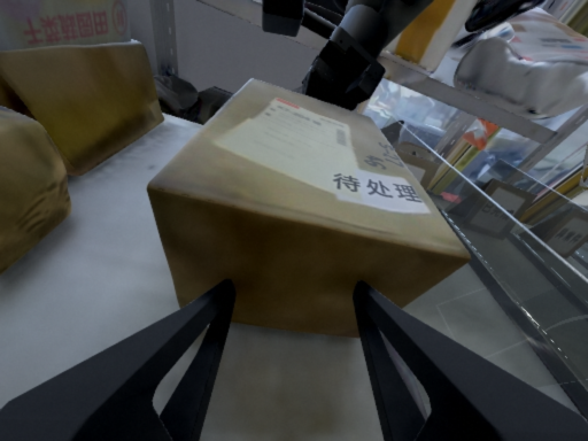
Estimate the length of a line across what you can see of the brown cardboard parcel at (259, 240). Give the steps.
Physical size ~ 19.2 cm
Edge pixels: (176, 300), (392, 147)
Size in pixels = sqrt((392 - 176)**2 + (300 - 147)**2) = 265 px
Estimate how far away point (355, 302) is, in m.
0.109
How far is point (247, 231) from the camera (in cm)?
8.0
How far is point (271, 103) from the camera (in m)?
0.172
